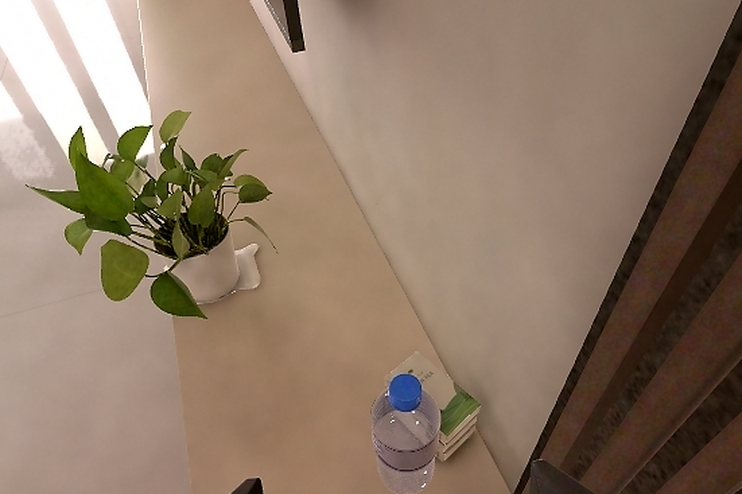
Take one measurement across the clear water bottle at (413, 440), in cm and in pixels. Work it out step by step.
True span ≈ 6.3 cm
Endpoints: (373, 440), (439, 440)
Span in the image = 439 - 373 = 66 px
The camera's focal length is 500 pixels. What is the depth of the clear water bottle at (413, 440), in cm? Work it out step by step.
Distance from the camera = focal length × true span / span in the image = 500 × 6.3 / 66 = 47.7 cm
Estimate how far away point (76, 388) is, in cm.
101.3
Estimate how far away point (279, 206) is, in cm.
91.7
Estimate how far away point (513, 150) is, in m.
0.354
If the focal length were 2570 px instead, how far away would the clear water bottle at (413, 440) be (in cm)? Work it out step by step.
Distance from the camera = focal length × true span / span in the image = 2570 × 6.3 / 66 = 245.3 cm
